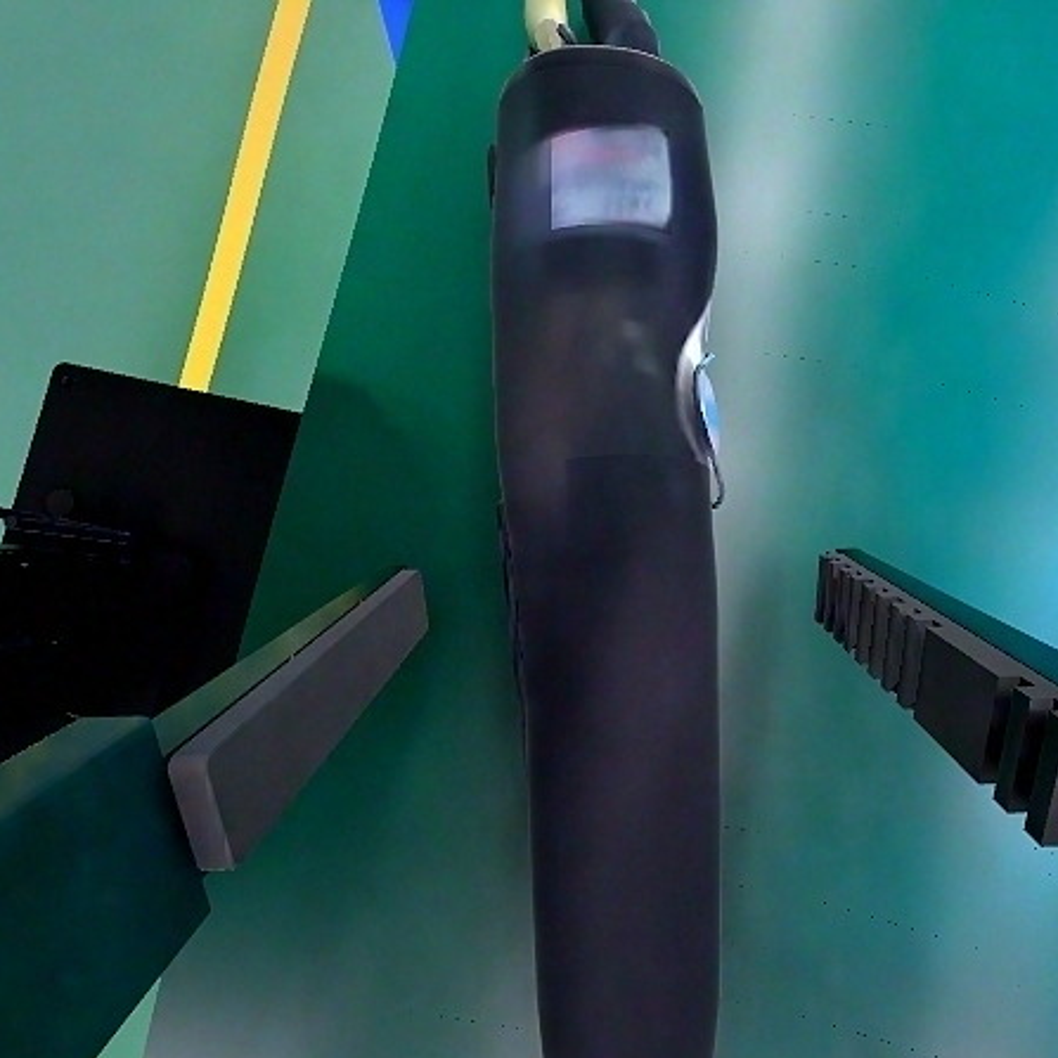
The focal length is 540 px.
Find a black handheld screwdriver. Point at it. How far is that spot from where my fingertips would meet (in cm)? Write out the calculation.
Where the fingertips would meet: at (621, 591), depth ≈ 9.7 cm
Black handheld screwdriver: at (583, 652), depth ≈ 9.0 cm
Ahead = object depth − fingertip depth = 9.0 − 9.7 = -0.7 cm
Right of the fingertips ≈ -0.6 cm
Down from the fingertips ≈ 1.0 cm
Straight-line distance = √(ahead² + right² + down²) = √((-0.7)² + (-0.6)² + 1.0²) = 1.4 cm
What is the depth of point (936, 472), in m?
0.129
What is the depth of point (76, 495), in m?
0.547
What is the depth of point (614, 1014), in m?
0.090
